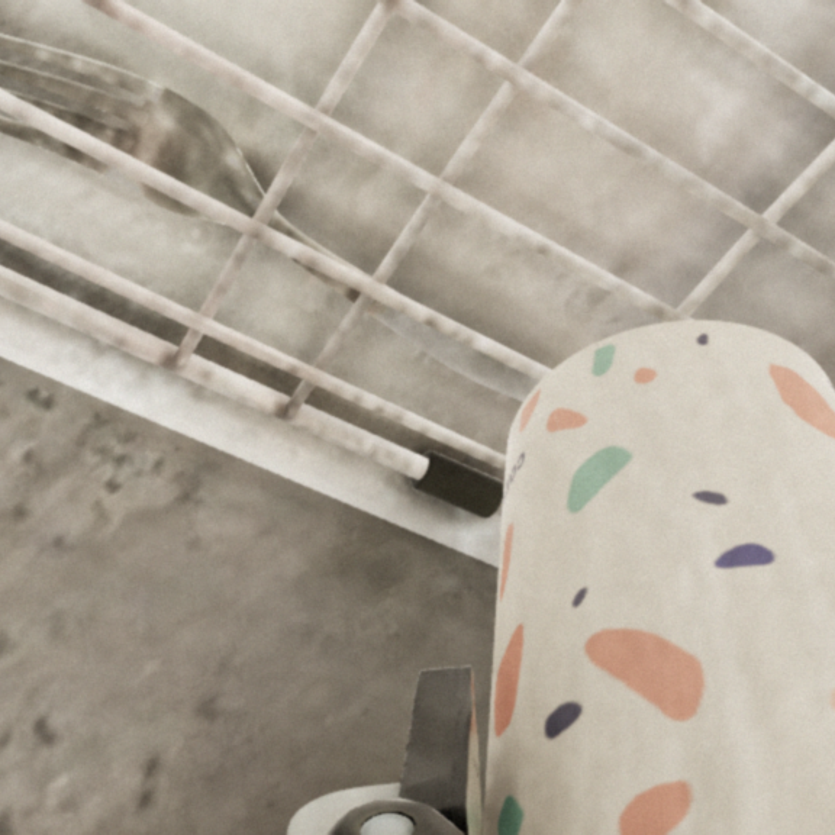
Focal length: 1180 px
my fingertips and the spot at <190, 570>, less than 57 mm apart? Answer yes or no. No.
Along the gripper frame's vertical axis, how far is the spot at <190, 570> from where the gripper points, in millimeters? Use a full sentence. The gripper's vertical error to the spot at <190, 570>, expressed in its own frame, is 11 mm down.
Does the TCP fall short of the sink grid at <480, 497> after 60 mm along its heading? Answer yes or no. Yes.
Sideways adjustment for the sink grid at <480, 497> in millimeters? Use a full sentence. Centering the tool tip on the sink grid at <480, 497> calls for a sideways translation of 36 mm to the left.
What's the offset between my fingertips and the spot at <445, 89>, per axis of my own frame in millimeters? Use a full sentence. The gripper-frame move from the fingertips to the spot at <445, 89> is 43 mm to the left, 89 mm up and 91 mm forward.
